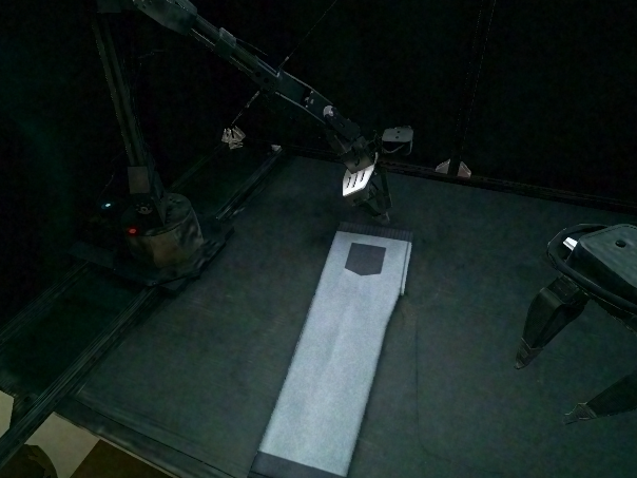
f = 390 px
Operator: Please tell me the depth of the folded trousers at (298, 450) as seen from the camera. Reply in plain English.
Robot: I'd estimate 47.9cm.
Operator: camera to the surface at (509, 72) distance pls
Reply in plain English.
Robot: 74.0cm or so.
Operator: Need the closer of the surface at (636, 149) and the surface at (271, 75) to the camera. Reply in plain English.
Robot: the surface at (271, 75)
